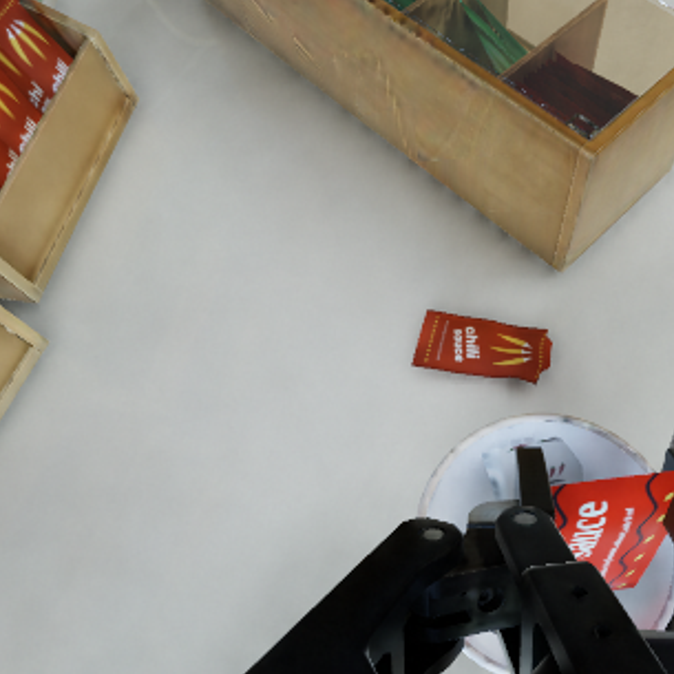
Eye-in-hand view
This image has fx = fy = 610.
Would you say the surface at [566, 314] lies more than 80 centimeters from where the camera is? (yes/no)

No.

